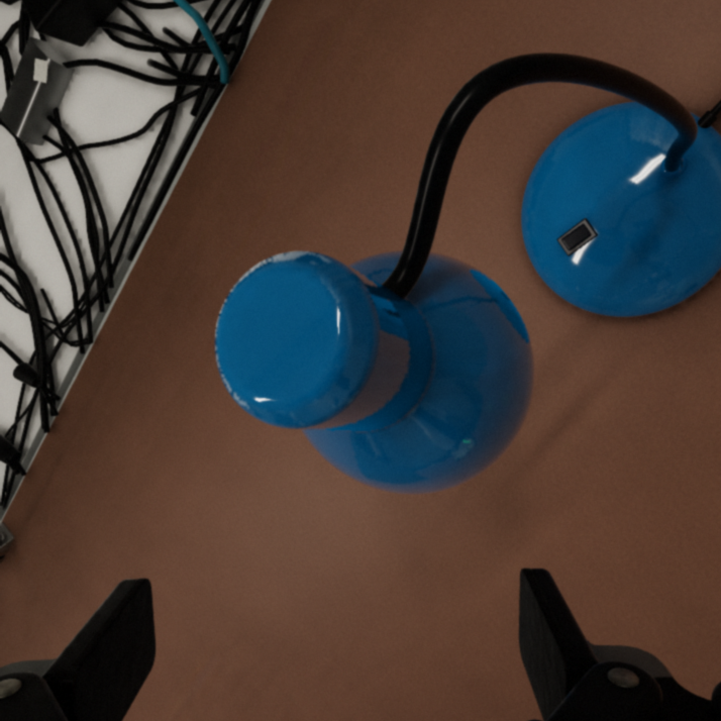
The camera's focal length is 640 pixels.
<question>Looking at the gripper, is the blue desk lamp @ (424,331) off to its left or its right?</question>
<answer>For the blue desk lamp @ (424,331), it's right.</answer>
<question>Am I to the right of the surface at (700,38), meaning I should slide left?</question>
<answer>No</answer>
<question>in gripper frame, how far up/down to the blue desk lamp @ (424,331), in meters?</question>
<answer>Move the gripper 0.057 meters up.</answer>
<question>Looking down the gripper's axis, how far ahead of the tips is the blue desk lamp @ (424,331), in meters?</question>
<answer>0.072 meters.</answer>
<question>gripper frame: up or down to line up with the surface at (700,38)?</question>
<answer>The gripper should go up.</answer>
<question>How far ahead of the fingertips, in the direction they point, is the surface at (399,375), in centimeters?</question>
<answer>Approx. 4.4 centimeters.</answer>
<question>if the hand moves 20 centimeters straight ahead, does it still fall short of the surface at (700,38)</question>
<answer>Yes</answer>
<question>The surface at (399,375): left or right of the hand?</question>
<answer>I'm going with right.</answer>
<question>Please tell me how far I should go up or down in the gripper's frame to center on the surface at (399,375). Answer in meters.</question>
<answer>Shift 0.047 meters up.</answer>
